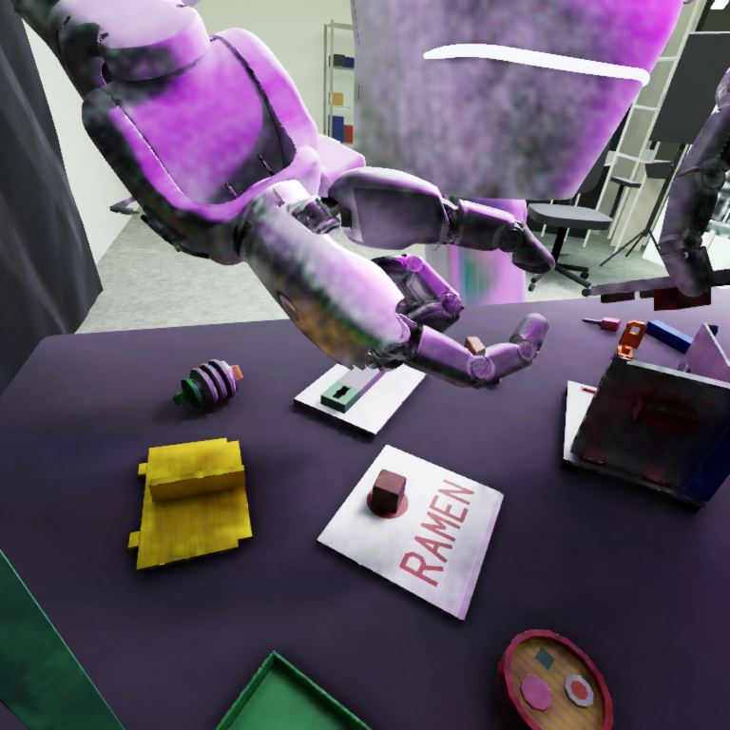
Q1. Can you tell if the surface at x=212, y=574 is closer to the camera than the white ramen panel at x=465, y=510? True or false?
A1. True.

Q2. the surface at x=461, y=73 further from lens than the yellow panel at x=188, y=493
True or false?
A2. True.

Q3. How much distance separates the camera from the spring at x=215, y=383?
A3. 35 centimetres.

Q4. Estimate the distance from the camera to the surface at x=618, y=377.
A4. 29 centimetres.

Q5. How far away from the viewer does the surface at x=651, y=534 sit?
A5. 29 centimetres.

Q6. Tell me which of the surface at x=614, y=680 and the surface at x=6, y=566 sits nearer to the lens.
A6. The surface at x=6, y=566.

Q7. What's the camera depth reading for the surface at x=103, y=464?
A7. 31 centimetres.

